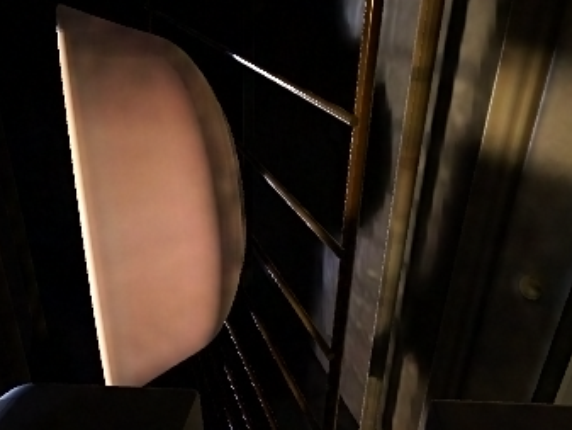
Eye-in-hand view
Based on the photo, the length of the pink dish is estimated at 8.7 cm.
